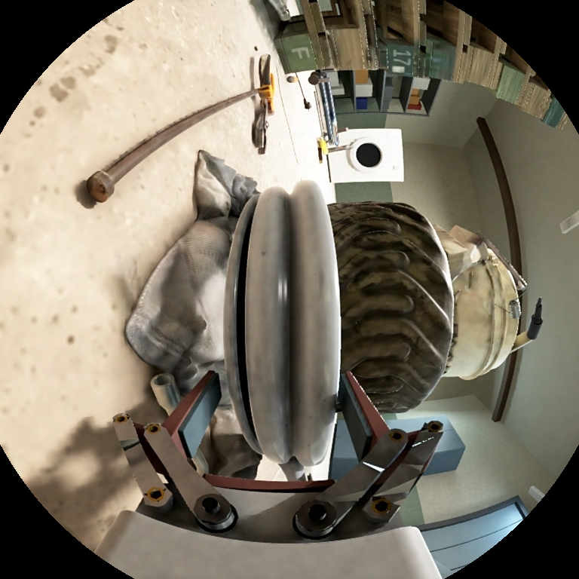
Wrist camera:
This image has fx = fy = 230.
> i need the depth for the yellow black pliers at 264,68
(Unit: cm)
Maybe 24.2cm.
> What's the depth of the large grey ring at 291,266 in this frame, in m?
Estimated at 0.136m.
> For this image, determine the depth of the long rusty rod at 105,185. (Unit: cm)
Approximately 7.2cm.
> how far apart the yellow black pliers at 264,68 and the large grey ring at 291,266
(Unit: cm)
36.3cm
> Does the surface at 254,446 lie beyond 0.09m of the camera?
Yep.
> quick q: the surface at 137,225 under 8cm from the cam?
Nope.
